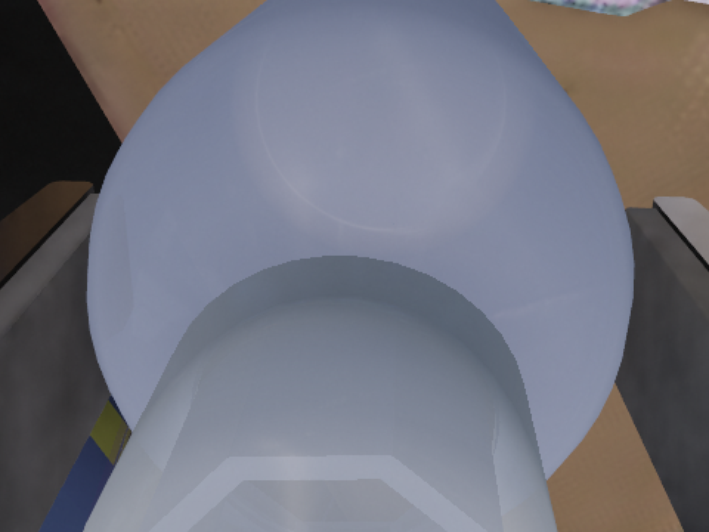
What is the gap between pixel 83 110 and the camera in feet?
2.175

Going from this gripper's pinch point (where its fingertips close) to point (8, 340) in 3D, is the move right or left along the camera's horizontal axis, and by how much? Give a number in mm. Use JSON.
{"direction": "left", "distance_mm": 26}

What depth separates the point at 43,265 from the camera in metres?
0.071

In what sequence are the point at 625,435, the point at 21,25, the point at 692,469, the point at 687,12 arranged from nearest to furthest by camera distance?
the point at 692,469 → the point at 687,12 → the point at 625,435 → the point at 21,25

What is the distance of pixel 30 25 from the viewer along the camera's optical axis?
2.101 ft

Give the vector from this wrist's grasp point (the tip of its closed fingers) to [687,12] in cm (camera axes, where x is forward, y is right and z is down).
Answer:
(8.5, 6.7, -5.3)

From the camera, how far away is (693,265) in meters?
0.073

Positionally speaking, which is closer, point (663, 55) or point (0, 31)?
point (663, 55)

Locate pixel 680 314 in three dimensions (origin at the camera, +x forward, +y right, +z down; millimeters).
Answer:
(70, 27, 4)

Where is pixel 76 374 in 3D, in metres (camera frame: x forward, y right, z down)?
(0.075, -0.024, 0.009)

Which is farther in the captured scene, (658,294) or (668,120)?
(668,120)

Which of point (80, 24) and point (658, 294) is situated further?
point (80, 24)

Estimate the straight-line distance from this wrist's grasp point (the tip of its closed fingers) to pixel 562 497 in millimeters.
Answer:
155

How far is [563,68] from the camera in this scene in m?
0.182

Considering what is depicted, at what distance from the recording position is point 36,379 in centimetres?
6.6

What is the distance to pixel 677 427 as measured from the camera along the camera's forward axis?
0.070 m

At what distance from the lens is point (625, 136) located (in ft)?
0.613

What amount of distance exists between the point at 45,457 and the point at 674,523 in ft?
0.645

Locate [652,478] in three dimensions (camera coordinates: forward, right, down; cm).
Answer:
(21.9, 7.6, 5.4)

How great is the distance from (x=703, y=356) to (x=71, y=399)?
0.169 feet

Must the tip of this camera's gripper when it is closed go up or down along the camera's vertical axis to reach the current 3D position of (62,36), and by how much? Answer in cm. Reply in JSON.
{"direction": "up", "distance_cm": 5.0}

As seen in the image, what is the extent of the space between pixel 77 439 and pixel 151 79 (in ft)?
0.423

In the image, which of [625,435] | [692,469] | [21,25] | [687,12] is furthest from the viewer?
[21,25]

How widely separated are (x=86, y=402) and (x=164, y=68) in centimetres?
12.5

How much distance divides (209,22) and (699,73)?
10.4 centimetres

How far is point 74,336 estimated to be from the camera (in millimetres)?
74
